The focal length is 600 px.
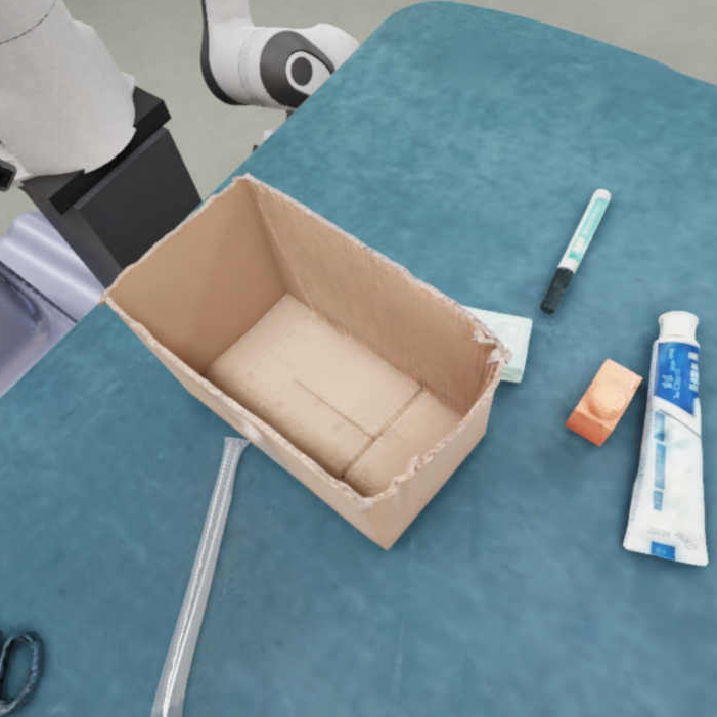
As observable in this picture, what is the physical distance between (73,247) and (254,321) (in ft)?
1.387

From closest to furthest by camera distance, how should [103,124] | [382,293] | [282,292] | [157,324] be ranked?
[382,293], [157,324], [282,292], [103,124]

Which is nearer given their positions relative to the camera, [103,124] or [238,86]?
[103,124]

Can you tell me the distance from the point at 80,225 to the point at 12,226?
20.50 inches

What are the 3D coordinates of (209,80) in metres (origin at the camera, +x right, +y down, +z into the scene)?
(-0.204, -0.379, 0.827)

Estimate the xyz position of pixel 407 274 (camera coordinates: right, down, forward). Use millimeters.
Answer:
(31, -53, 380)

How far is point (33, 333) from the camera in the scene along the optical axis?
740mm

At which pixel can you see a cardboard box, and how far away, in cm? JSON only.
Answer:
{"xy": [262, 331], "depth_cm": 54.6}

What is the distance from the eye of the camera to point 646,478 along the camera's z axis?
1.454 ft

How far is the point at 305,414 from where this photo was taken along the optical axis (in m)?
0.504

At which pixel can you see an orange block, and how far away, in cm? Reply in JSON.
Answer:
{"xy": [607, 397], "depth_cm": 43.9}

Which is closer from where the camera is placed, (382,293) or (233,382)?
(382,293)

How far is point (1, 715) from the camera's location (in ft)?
1.383

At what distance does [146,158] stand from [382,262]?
42.8cm

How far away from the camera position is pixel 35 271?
1.075m

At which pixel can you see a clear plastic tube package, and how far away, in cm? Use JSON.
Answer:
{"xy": [168, 710], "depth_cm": 40.8}

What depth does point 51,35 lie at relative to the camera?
1.815 ft

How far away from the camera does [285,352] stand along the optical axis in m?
0.534

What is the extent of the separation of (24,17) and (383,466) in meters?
0.491

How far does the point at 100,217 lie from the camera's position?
67.9cm
